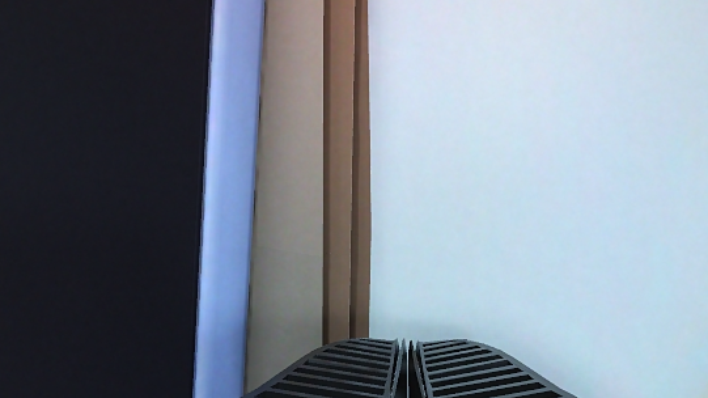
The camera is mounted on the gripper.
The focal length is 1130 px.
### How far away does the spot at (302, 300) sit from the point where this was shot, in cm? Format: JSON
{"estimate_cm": 20.9}

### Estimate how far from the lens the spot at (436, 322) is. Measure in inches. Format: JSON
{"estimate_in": 8.0}

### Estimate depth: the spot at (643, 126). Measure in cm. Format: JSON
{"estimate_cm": 17.4}

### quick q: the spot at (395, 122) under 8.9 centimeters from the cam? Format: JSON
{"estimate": false}

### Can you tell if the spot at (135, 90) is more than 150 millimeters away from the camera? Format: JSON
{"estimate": true}

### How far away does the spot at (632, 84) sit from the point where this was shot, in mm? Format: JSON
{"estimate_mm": 175}

